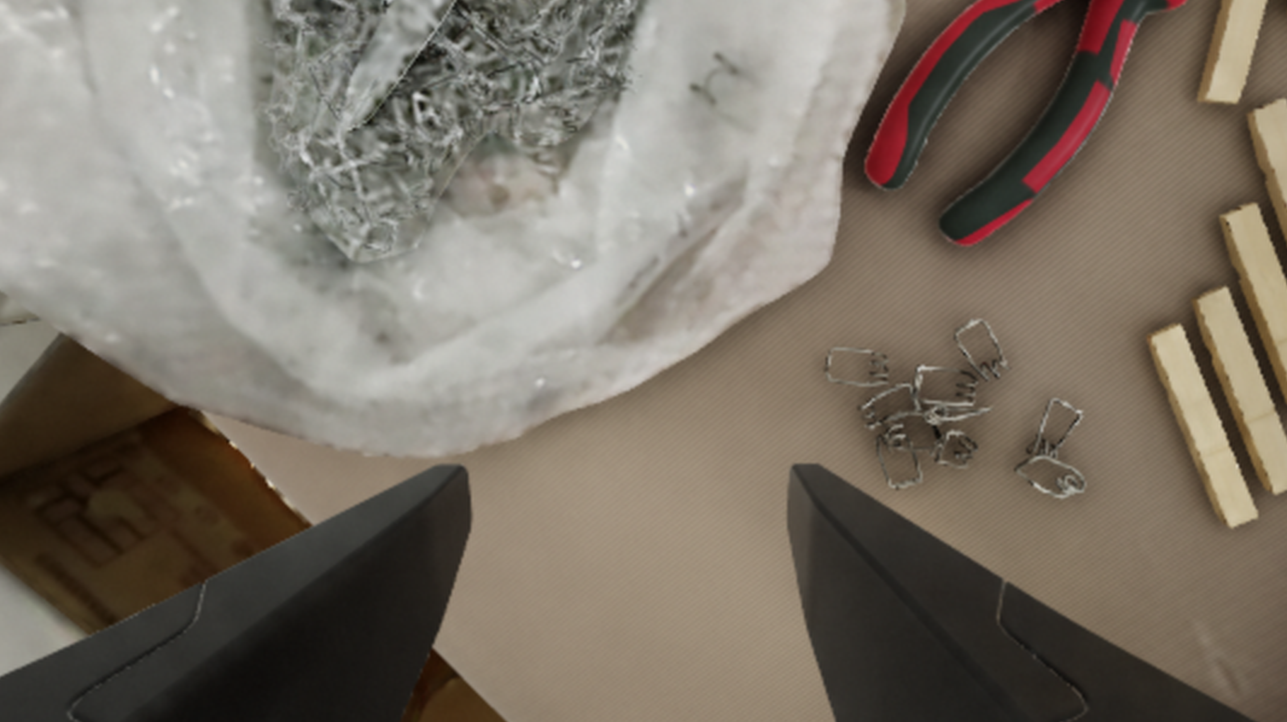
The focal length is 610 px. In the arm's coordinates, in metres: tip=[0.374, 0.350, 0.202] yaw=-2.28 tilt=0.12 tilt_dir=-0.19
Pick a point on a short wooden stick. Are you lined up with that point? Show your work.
Short wooden stick: at (1218, 457)
Where the gripper would land: (671, 346)
Gap right in the picture ≈ 0.184 m
Gap up in the picture ≈ -0.039 m
Picture right, in the arm's axes = (cos(yaw), sin(yaw)) = (cos(-2.28), sin(-2.28)) = (-0.651, -0.759)
Picture up, in the arm's axes = (-sin(yaw), cos(yaw)) = (0.759, -0.651)
Move = gap right × picture right + gap up × picture up = 0.184 × (-0.651, -0.759) + (-0.039) × (0.759, -0.651) = (-0.149, -0.114) m
New position = tip + move = (0.374, 0.350) + (-0.149, -0.114) = (0.225, 0.236) m
Length of the move = √((-0.149)² + (-0.114)²) = 0.188 m
Lined up (within 0.02 m)? 0.188 ≥ 0.02, so no
